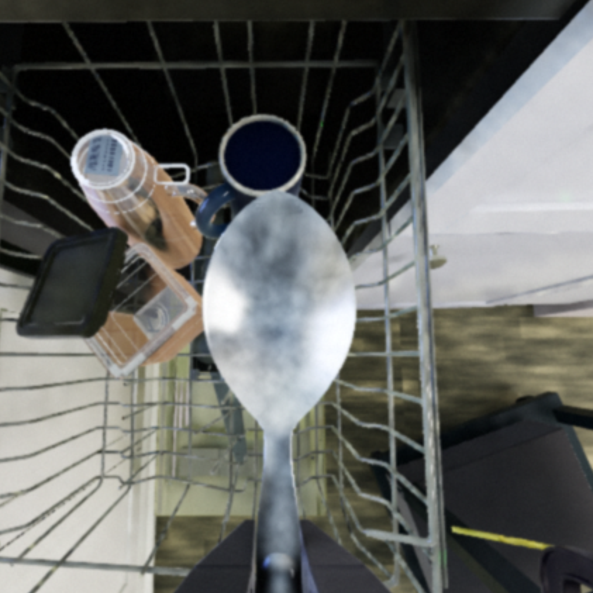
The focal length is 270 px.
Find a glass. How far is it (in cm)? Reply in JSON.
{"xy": [107, 168], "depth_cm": 20.2}
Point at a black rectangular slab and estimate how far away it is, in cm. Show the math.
Location: (88, 265)
Opposite edges: (55, 339), (91, 231)
Apparent size = sqrt((91 - 55)^2 + (339 - 231)^2) = 114 px
Physical size: about 10.0 cm
Depth = focal length * physical size / apparent size = 270 * 10.0 / 114 = 23.7 cm
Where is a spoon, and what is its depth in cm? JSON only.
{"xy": [302, 341], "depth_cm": 8.0}
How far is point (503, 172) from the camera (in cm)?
22.1
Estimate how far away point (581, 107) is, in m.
0.163
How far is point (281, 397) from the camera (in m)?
0.074
